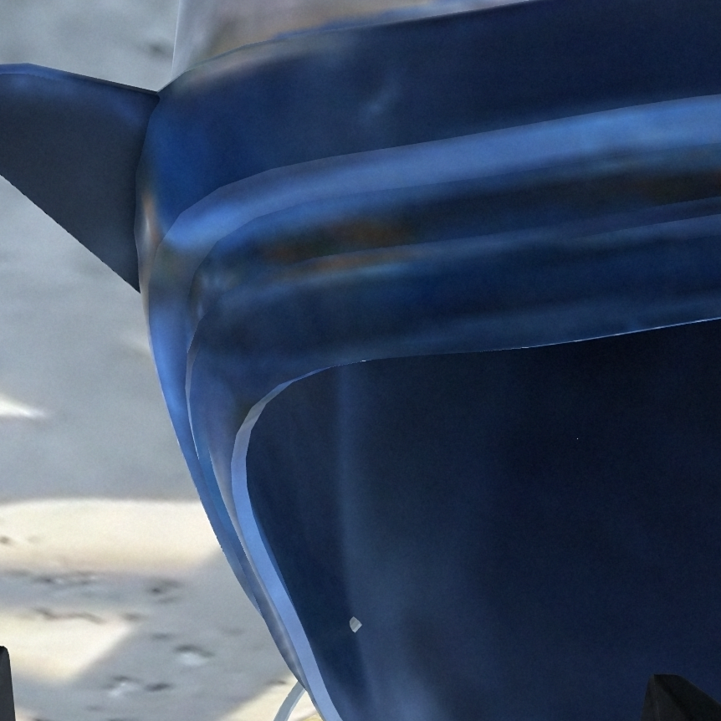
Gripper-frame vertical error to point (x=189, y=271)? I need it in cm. up: 2.1 centimetres
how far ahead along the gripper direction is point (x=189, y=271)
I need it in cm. 6.2 centimetres
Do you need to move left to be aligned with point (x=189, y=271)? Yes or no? yes
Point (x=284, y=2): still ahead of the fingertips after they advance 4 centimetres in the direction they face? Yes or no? yes
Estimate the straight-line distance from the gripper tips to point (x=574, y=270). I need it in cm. 5.5 centimetres
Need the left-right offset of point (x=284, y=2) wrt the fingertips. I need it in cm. left: 0.7 centimetres
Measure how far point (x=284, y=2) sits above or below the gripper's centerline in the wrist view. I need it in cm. up: 5.3 centimetres
